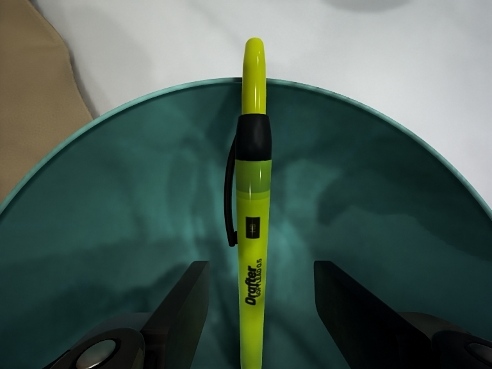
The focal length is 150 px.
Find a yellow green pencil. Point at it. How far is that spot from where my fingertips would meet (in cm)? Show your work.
Where the fingertips would meet: pixel (262, 282), depth ≈ 6.7 cm
Yellow green pencil: pixel (247, 145), depth ≈ 4.7 cm
Forward = object depth − fingertip depth = 4.7 − 6.7 = -2.0 cm
Right of the fingertips ≈ -0.7 cm
Down from the fingertips ≈ -5.5 cm
Straight-line distance = √(forward² + right² + down²) = √((-2.0)² + (-0.7)² + (-5.5)²) = 5.9 cm
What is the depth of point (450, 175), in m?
0.049
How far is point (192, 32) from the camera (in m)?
0.128
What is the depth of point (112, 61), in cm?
12.5
